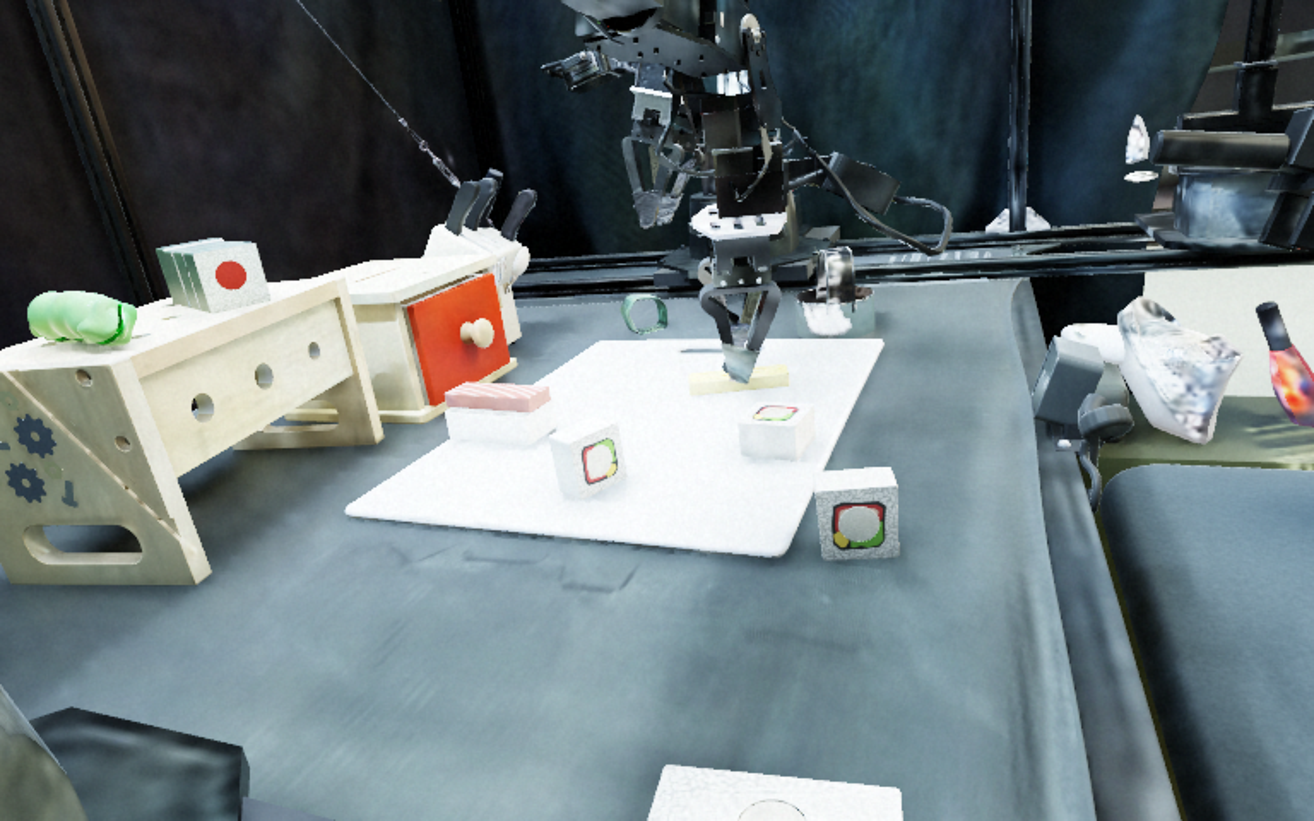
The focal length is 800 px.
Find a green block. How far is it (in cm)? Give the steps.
Position in the image: (221, 272)
Edges: (219, 246), (235, 309)
Size in pixels = sqrt((235 - 219)**2 + (309 - 246)**2) = 65 px
Actual size ~ 3.8 cm
Distance = focal length * actual size / size in pixels = 800 * 3.8 / 65 = 46.8 cm
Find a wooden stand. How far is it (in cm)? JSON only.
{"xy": [55, 464], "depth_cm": 42.0}
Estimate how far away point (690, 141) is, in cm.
79.8
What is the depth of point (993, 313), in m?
0.74
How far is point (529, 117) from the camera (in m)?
1.19
